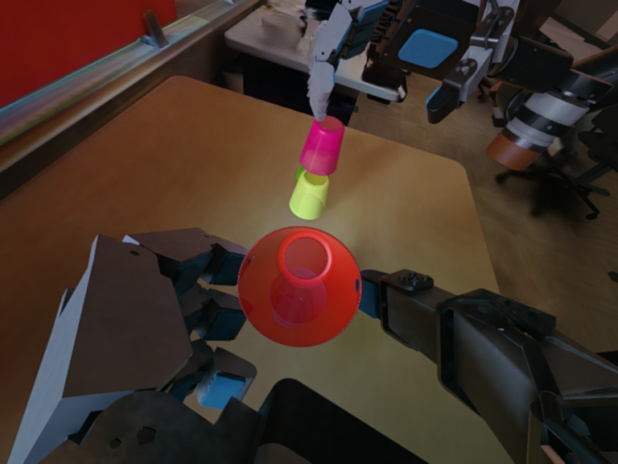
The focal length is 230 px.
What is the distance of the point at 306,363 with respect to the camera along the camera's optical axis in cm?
34.5

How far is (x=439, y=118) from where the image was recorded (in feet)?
0.788

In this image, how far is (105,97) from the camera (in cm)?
53.1

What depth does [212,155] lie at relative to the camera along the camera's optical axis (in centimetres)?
54.1

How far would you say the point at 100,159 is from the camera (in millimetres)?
471

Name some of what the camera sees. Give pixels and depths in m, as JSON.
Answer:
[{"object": "yellow plastic cup", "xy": [309, 206], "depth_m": 0.465}, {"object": "red plastic cup", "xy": [311, 280], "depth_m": 0.230}, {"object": "pink plastic cup", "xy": [319, 147], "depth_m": 0.407}]

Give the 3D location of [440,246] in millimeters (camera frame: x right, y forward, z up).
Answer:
(297, 527, -34)

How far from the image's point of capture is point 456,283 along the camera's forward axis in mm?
481

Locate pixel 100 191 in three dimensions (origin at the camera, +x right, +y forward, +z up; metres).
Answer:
(-0.386, 0.432, 0.075)

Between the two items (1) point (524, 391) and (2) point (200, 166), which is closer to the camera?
(1) point (524, 391)

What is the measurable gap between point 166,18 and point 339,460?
1.016m

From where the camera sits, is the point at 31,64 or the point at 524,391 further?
the point at 31,64

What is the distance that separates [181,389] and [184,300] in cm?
4.5

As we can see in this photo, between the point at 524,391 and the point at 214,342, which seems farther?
the point at 214,342

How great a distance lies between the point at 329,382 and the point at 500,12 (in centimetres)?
45.2

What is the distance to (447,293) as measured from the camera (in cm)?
11.3

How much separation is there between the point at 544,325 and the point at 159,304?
11.8 centimetres

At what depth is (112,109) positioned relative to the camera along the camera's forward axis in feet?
1.955
